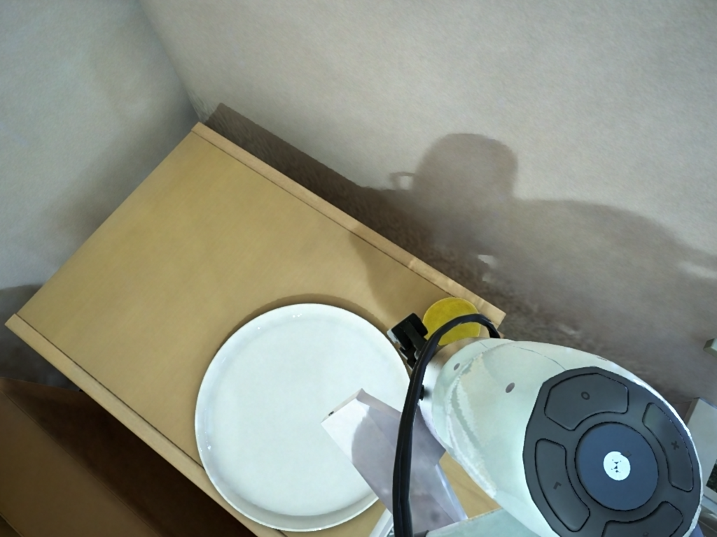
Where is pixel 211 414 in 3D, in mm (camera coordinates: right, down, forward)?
(-182, 180, 597)

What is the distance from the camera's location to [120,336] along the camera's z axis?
25.20 inches

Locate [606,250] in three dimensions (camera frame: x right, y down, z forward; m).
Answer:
(0.293, -0.021, 0.570)

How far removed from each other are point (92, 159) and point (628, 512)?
93.8 cm

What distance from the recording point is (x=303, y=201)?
70.4 centimetres

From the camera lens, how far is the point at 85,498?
610 millimetres

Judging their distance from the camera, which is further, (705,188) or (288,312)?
(288,312)

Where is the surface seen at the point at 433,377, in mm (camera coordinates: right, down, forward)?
(50, 73, 324)

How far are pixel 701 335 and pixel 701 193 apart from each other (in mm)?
253

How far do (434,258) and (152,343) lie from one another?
498 mm

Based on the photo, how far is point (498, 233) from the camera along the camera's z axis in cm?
68.4

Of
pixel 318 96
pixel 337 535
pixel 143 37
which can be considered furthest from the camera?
pixel 143 37

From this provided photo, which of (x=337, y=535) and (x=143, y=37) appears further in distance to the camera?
(x=143, y=37)

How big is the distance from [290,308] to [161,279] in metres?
0.191

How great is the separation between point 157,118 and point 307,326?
0.580m

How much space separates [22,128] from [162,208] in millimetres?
250

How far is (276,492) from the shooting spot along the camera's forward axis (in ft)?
1.855

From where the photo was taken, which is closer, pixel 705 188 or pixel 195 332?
pixel 705 188

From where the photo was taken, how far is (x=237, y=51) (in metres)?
0.711

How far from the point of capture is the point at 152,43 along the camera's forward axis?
83.6 cm

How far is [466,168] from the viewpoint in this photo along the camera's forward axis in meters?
0.605

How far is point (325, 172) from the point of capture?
0.872m

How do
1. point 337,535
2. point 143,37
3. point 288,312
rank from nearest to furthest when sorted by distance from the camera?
point 337,535 < point 288,312 < point 143,37
